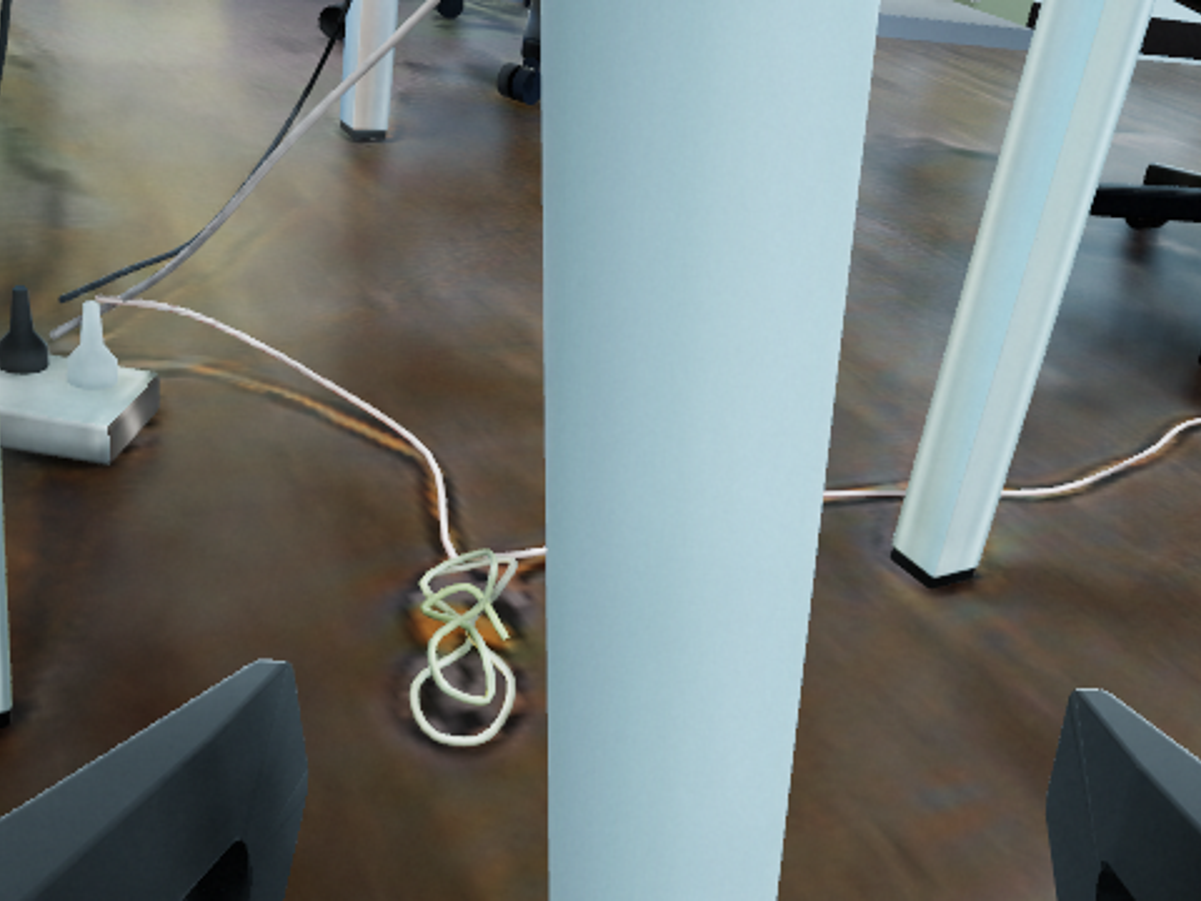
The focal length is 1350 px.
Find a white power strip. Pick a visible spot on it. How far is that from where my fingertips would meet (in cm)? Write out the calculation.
Where the fingertips would meet: at (681, 731), depth ≈ 11.5 cm
White power strip: at (46, 419), depth ≈ 94.2 cm
Ahead = object depth − fingertip depth = 94.2 − 11.5 = 82.7 cm
Right of the fingertips ≈ -47.3 cm
Down from the fingertips ≈ -4.6 cm
Straight-line distance = √(ahead² + right² + down²) = √(82.7² + (-47.3)² + (-4.6)²) = 95.4 cm
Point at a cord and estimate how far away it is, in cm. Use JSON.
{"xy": [451, 624], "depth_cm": 82.2}
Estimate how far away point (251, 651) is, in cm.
80.7
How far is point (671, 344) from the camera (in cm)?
6.8
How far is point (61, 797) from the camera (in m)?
0.082
